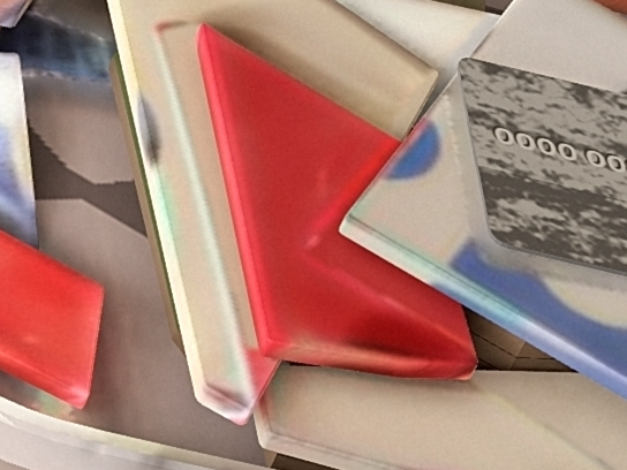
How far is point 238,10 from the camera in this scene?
2.043 feet

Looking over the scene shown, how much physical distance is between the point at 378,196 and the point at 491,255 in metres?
0.022

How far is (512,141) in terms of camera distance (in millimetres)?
609

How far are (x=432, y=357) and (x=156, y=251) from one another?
58 mm

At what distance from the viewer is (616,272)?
0.593m

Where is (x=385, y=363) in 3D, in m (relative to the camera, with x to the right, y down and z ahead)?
(0.012, 0.021, 0.565)

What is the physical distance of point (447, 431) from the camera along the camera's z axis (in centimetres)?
57.1

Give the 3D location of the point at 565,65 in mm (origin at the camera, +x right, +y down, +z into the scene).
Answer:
(47, -32, 635)

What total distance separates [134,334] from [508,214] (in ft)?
0.224

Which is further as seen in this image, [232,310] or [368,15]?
[368,15]

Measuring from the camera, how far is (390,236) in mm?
578

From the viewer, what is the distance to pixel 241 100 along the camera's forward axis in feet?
1.963

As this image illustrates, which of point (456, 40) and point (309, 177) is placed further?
point (456, 40)

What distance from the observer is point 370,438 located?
564 millimetres

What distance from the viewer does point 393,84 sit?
0.624m

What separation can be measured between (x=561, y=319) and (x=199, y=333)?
64 millimetres
